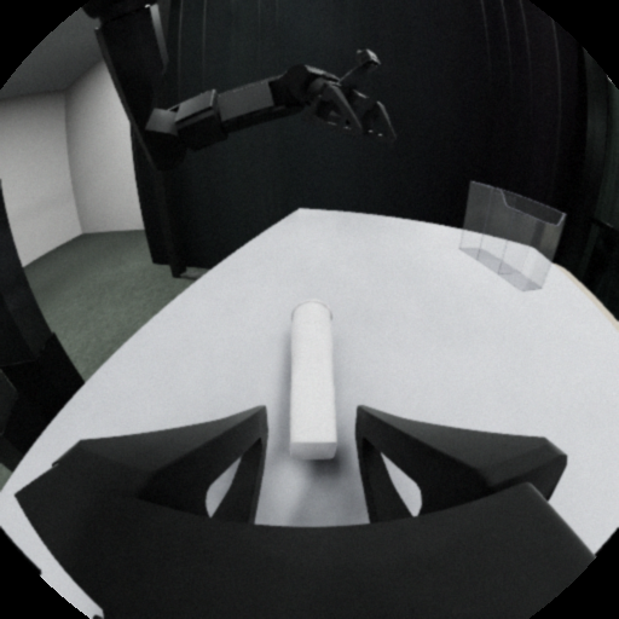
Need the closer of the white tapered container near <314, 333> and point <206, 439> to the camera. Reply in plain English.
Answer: Of the white tapered container near <314, 333> and point <206, 439>, the lower depth value goes to point <206, 439>.
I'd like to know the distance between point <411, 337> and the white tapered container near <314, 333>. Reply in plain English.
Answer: The direct distance between point <411, 337> and the white tapered container near <314, 333> works out to 7.3 centimeters.
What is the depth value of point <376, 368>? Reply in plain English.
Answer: Point <376, 368> is at a depth of 14.2 centimeters.
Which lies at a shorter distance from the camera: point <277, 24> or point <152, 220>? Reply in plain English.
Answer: Of point <152, 220> and point <277, 24>, the one nearer the lens is point <277, 24>.
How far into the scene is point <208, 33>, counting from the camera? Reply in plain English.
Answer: The range from the camera to point <208, 33> is 73.4 centimeters.
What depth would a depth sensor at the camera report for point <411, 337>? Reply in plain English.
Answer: The range from the camera to point <411, 337> is 16.4 centimeters.
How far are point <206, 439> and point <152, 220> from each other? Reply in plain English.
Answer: The 3D distance between point <206, 439> and point <152, 220> comes to 194.3 centimeters.
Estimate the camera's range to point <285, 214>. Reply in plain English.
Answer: Point <285, 214> is at a depth of 128.9 centimeters.
